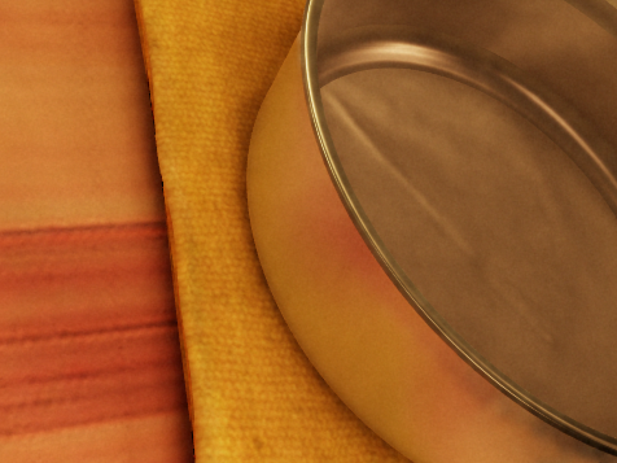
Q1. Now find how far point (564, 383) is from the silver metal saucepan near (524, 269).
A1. The direct distance between the silver metal saucepan near (524, 269) and point (564, 383) works out to 2.1 centimeters.

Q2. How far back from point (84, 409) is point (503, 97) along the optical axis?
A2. The difference in camera distance, point (503, 97) minus point (84, 409), is 6.4 centimeters.

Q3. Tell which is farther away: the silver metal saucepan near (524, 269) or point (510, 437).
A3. In terms of distance to the camera, between the silver metal saucepan near (524, 269) and point (510, 437) the larger belongs to the silver metal saucepan near (524, 269).

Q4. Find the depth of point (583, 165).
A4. Point (583, 165) appears at a camera distance of 26.4 centimeters.

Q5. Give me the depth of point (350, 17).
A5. Point (350, 17) appears at a camera distance of 23.9 centimeters.

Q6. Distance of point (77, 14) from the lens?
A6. Relative to the camera, point (77, 14) sits at a depth of 23.4 centimeters.

